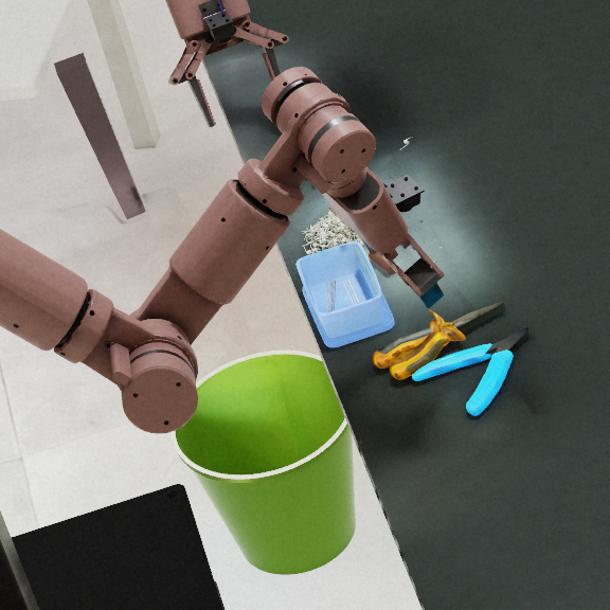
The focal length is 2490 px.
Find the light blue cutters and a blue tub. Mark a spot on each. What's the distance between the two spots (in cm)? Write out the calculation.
Light blue cutters: at (486, 386), depth: about 246.0 cm
Blue tub: at (355, 261), depth: about 266.1 cm
Offset in the image plane: about 16.6 cm
Depth offset = 266.1 - 246.0 = 20.1 cm
Straight-line distance = sqrt(offset in the image plane^2 + depth offset^2) = sqrt(16.6^2 + 20.1^2) = 26.1 cm
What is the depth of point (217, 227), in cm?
218.6
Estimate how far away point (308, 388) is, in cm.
356.4
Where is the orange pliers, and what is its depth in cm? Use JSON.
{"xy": [426, 346], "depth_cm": 252.2}
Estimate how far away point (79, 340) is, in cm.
215.6
